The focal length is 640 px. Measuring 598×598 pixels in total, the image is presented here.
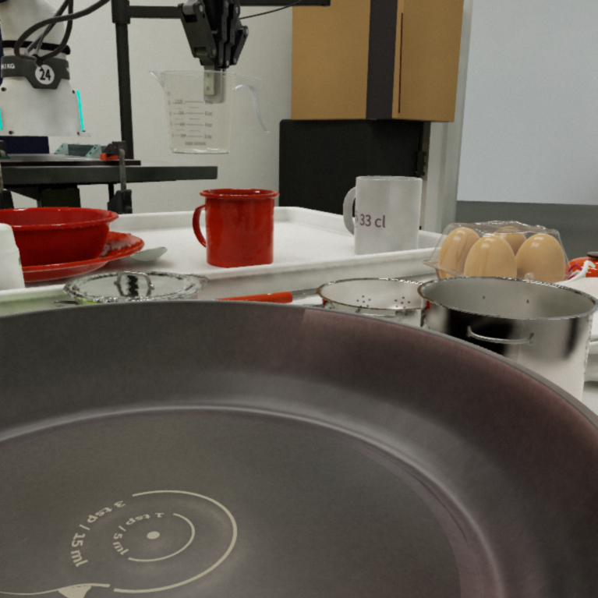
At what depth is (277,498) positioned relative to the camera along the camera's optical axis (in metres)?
0.261

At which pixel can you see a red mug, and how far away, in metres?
(239,230), 0.699 metres

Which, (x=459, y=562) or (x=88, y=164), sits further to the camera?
(x=88, y=164)

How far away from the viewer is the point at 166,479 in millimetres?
275

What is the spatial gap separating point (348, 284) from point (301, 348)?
0.549 ft

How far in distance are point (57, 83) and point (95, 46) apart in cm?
138.9

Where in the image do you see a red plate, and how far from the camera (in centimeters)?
[115, 245], 74.7 centimeters

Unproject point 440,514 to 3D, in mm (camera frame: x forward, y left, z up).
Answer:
(253, -56, -85)

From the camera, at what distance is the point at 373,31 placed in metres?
2.369

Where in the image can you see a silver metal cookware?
(168, 283)

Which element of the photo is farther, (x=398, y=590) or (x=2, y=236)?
(x=2, y=236)

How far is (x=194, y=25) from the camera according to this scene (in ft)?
2.218

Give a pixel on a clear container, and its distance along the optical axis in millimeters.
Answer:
(208, 130), 679 millimeters

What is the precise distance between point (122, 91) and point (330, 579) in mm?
1504

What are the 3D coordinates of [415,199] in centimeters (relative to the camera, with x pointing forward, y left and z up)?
(77.1, -14.1, 11.9)

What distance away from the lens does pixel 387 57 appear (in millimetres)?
2333

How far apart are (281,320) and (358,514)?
0.441 feet

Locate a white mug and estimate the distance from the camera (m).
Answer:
(389, 215), 0.763 m

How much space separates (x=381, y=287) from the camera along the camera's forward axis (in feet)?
1.700

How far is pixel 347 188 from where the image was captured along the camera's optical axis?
262.0 cm

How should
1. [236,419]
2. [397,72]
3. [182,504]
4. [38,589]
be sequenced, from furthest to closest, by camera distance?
1. [397,72]
2. [236,419]
3. [182,504]
4. [38,589]

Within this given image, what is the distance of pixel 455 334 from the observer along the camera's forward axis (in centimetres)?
33.2
